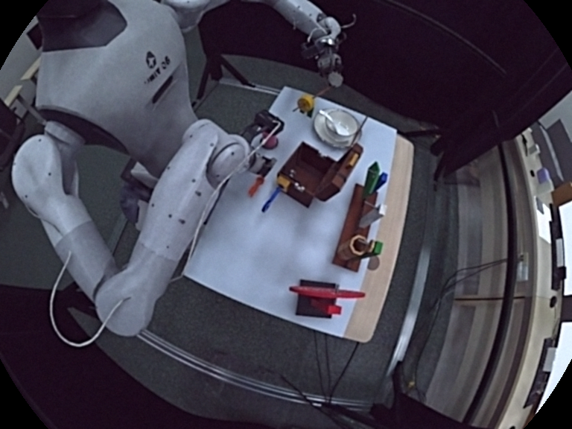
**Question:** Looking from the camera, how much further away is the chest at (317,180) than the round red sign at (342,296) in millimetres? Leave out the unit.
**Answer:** 296

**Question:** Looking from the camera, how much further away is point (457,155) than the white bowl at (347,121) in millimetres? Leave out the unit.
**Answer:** 594

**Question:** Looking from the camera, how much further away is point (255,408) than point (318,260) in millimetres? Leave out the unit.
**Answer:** 340

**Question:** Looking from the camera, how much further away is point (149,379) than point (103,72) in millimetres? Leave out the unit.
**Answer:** 744

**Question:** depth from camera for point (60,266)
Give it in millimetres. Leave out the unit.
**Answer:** 1080

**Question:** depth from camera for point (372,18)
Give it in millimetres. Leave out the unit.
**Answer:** 1025

